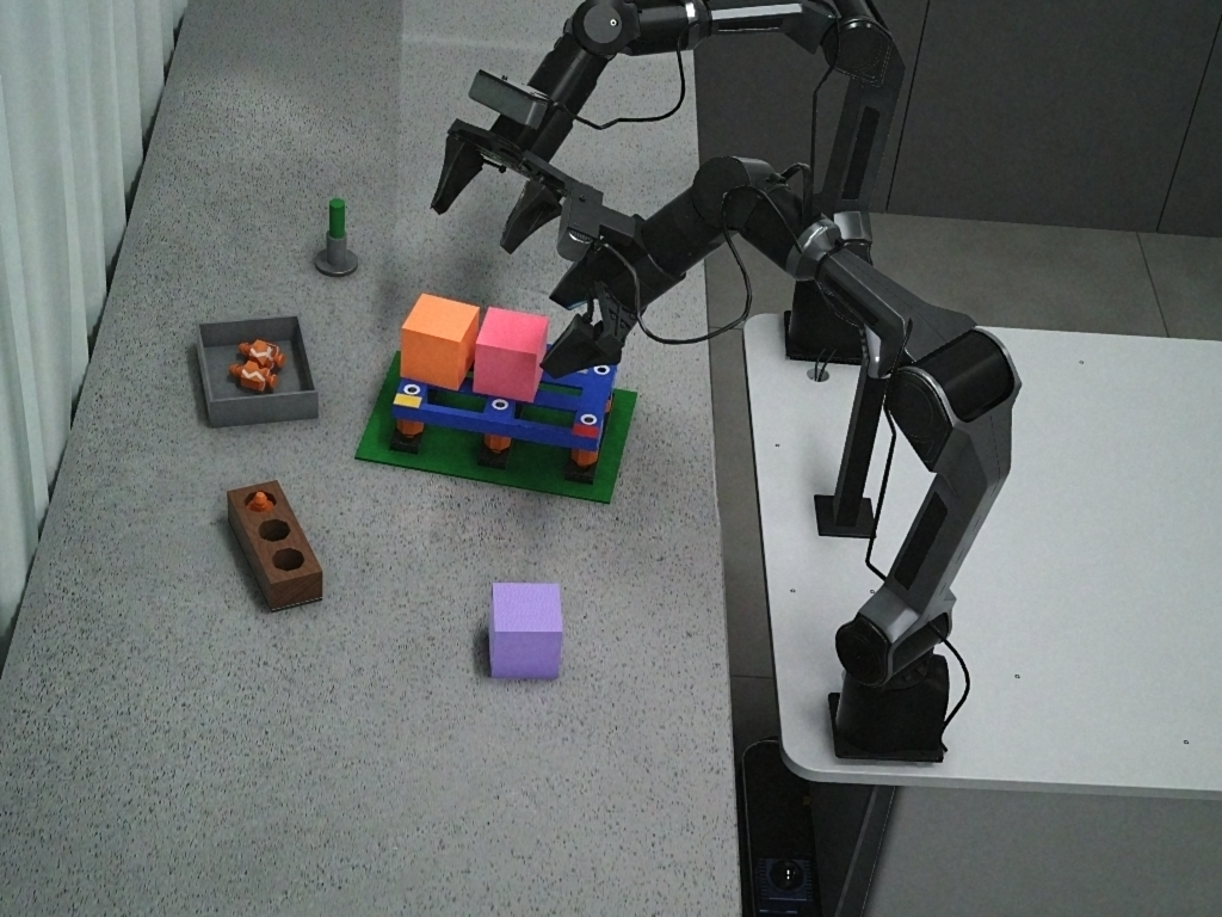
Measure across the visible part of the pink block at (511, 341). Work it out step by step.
Actual span ≈ 8.4 cm
Endpoints: (501, 397), (517, 311)
Span in pixels = √((517 - 501)² + (397 - 311)²) = 87 px
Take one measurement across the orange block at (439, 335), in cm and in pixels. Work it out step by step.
Actual span ≈ 8.3 cm
Endpoints: (428, 383), (449, 299)
Span in pixels = √((449 - 428)² + (383 - 299)²) = 87 px
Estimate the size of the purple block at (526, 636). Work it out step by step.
Actual span ≈ 8.3 cm
Endpoints: (526, 582), (526, 677)
Span in pixels = 677 - 582 = 95 px
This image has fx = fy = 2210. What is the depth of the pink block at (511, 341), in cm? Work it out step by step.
Depth = focal length × actual span / span in pixels = 2210 × 8.4 / 87 = 213.4 cm
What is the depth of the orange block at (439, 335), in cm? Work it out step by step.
Depth = focal length × actual span / span in pixels = 2210 × 8.3 / 87 = 210.8 cm
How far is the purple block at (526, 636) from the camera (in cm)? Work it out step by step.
Depth = focal length × actual span / span in pixels = 2210 × 8.3 / 95 = 193.1 cm
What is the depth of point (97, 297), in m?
2.288
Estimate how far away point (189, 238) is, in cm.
237.4
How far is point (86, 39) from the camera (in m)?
2.109
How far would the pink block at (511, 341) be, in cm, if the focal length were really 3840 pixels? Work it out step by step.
Depth = focal length × actual span / span in pixels = 3840 × 8.4 / 87 = 370.8 cm
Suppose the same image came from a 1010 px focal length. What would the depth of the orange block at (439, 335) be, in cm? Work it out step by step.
Depth = focal length × actual span / span in pixels = 1010 × 8.3 / 87 = 96.4 cm
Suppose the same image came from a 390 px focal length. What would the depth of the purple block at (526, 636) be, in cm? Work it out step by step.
Depth = focal length × actual span / span in pixels = 390 × 8.3 / 95 = 34.1 cm
